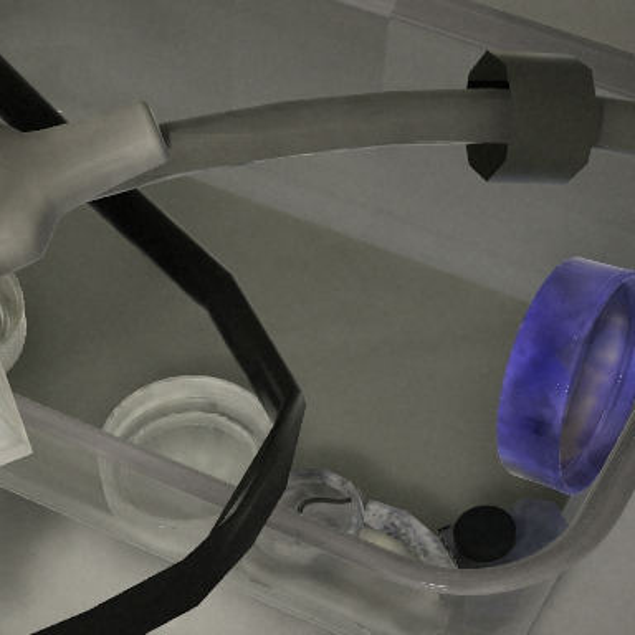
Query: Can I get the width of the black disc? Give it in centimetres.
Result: I'd put it at 1.1 cm.
